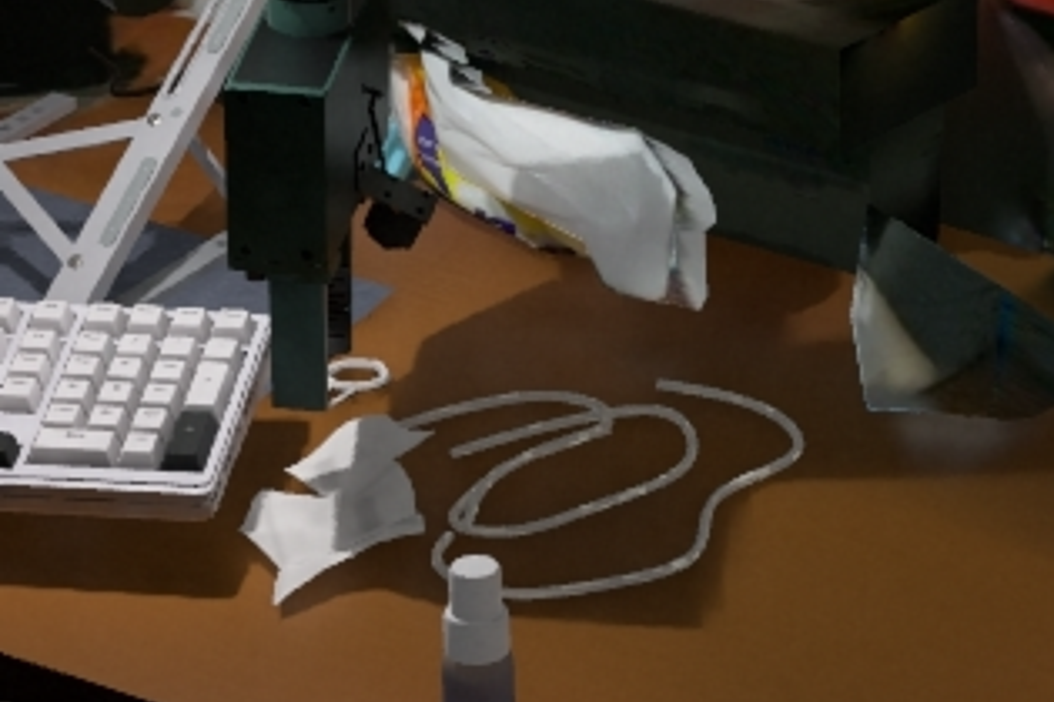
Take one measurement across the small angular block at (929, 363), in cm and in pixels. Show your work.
True span ≈ 7.7 cm
Endpoints: (900, 410), (984, 277)
Apparent span = √((984 - 900)² + (410 - 277)²) = 157 px
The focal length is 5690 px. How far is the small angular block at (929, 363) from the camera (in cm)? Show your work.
Distance from the camera = focal length × true span / apparent span = 5690 × 7.7 / 157 = 279.1 cm
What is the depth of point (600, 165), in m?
2.694
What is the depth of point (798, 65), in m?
2.693
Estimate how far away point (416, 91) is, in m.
2.788
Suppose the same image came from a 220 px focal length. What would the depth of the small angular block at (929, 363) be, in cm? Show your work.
Distance from the camera = focal length × true span / apparent span = 220 × 7.7 / 157 = 10.8 cm
